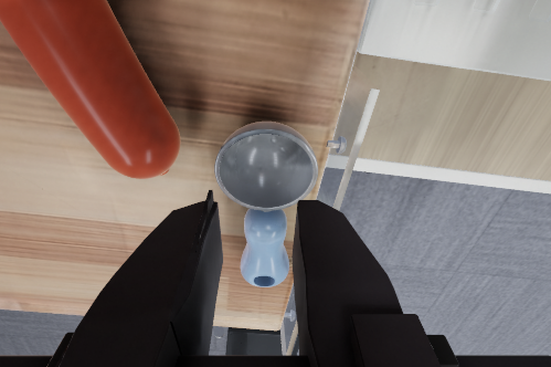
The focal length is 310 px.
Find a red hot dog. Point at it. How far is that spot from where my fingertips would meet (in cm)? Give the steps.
Where the fingertips would meet: pixel (257, 229), depth ≈ 8.6 cm
Red hot dog: pixel (118, 127), depth ≈ 9.1 cm
Forward = object depth - fingertip depth = 9.1 - 8.6 = 0.5 cm
Right of the fingertips ≈ -4.1 cm
Down from the fingertips ≈ -3.0 cm
Straight-line distance = sqrt(forward^2 + right^2 + down^2) = sqrt(0.5^2 + (-4.1)^2 + (-3.0)^2) = 5.1 cm
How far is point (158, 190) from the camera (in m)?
0.137
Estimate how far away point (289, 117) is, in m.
0.118
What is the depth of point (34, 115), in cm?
11.7
